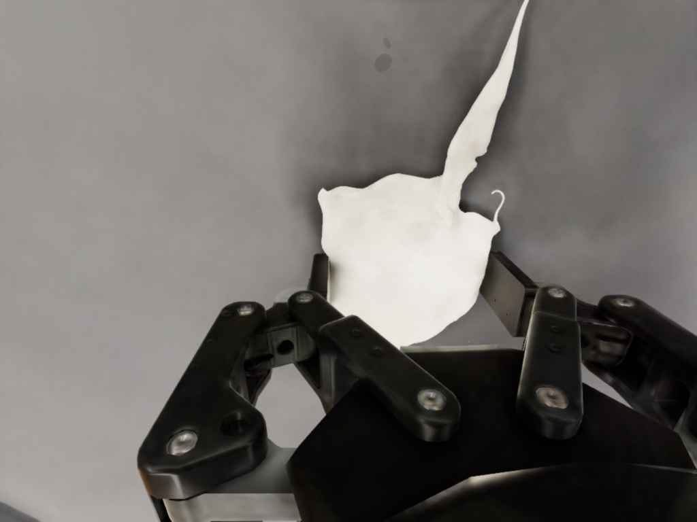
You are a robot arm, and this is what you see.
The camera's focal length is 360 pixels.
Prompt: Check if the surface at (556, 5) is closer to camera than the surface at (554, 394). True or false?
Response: false

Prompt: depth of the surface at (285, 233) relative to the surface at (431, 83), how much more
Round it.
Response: 3 centimeters

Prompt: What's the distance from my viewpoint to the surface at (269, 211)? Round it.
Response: 16 centimeters

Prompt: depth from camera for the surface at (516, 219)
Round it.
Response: 16 centimeters

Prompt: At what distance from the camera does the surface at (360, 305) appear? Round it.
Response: 16 centimeters

